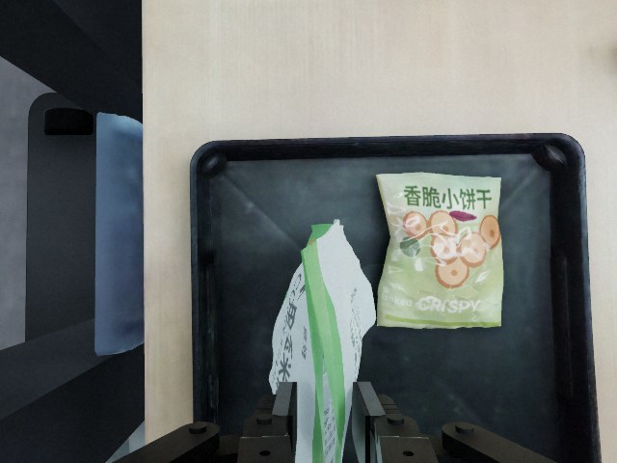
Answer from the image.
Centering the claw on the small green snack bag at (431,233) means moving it 81 millimetres to the right and 71 millimetres up.
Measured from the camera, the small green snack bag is 308 millimetres away.
